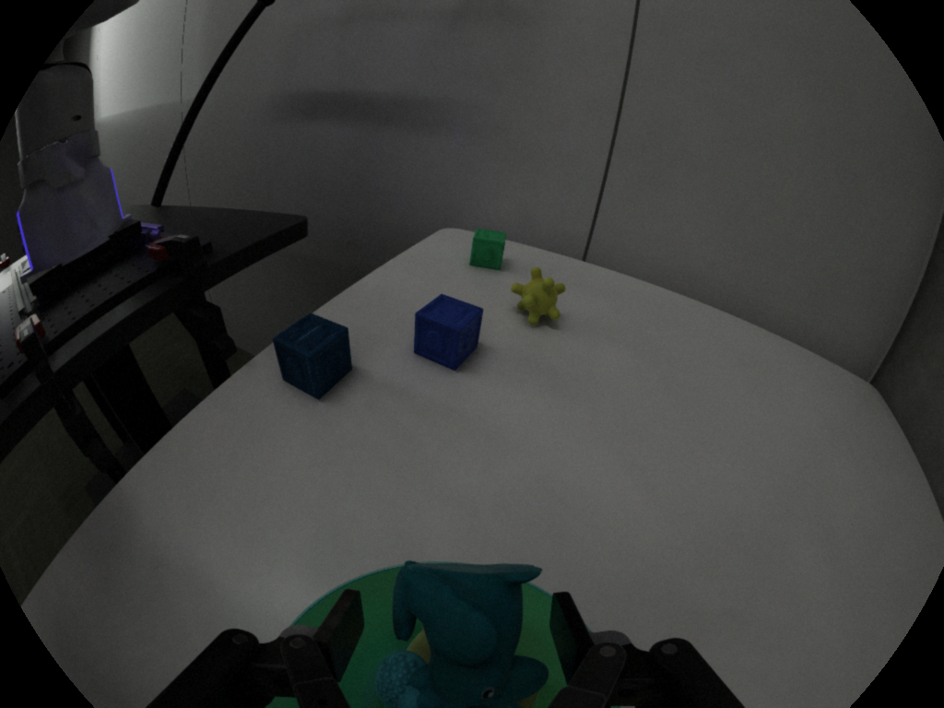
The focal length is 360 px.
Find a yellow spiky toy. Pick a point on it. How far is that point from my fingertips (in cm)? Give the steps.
Where the fingertips would meet: at (457, 602), depth: about 12.6 cm
Yellow spiky toy: at (538, 302), depth: about 45.1 cm
Ahead = object depth - fingertip depth = 45.1 - 12.6 = 32.5 cm
Right of the fingertips: about 9.2 cm
Down from the fingertips: about -17.1 cm
Straight-line distance = sqrt(ahead^2 + right^2 + down^2) = sqrt(32.5^2 + 9.2^2 + (-17.1)^2) = 37.9 cm
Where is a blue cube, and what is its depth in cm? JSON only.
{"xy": [454, 334], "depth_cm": 35.4}
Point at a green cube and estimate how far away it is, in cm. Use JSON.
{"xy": [493, 247], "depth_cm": 57.6}
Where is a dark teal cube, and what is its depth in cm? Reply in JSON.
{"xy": [318, 338], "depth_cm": 30.9}
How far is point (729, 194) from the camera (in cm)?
50.6
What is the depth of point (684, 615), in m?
0.18
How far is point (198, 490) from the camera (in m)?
0.22
